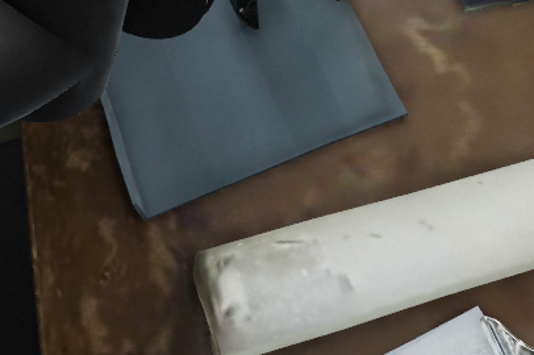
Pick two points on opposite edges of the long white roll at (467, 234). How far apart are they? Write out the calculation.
Real span ~ 9.2 cm
Edge pixels: (452, 181), (481, 285)
Apparent span = sqrt((481 - 452)**2 + (285 - 181)**2) = 108 px
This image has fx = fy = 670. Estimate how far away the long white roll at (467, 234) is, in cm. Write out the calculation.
Depth = focal length * real span / apparent span = 670 * 9.2 / 108 = 57.1 cm
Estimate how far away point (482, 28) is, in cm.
79.7
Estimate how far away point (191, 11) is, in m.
0.42
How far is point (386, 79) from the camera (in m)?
0.75
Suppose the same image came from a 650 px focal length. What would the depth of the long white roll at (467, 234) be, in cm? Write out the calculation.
Depth = focal length * real span / apparent span = 650 * 9.2 / 108 = 55.4 cm
